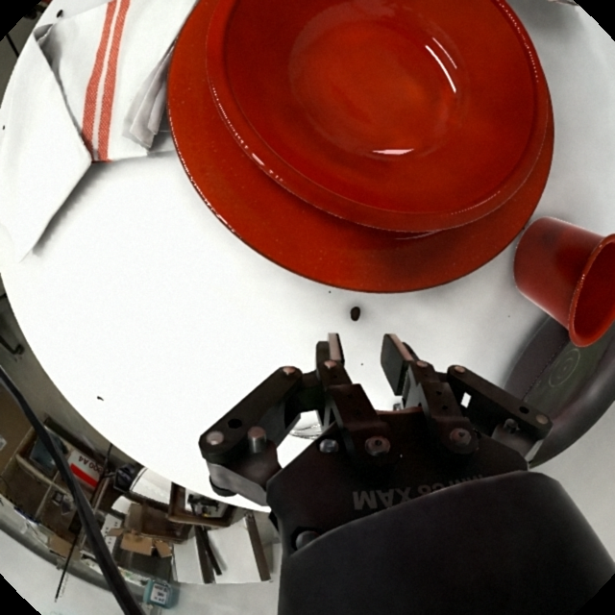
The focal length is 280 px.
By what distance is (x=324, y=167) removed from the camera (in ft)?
0.410

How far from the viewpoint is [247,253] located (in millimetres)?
192

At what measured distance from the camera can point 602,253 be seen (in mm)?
137

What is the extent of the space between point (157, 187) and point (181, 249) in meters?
0.050

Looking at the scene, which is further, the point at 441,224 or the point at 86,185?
the point at 86,185

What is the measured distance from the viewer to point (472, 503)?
31 mm

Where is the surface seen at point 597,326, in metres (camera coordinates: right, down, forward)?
(0.241, 0.016, 0.143)

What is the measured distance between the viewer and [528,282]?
0.586 feet

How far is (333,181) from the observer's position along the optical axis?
11.8 centimetres

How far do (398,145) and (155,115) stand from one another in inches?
5.71

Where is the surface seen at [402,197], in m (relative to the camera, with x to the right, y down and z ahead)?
(0.046, -0.053, 0.123)

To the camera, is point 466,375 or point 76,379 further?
point 76,379

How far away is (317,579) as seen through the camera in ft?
0.100

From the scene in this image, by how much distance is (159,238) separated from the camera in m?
0.184

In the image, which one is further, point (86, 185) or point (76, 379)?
point (76, 379)

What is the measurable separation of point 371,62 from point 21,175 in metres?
0.279

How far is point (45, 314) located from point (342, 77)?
13.52 inches
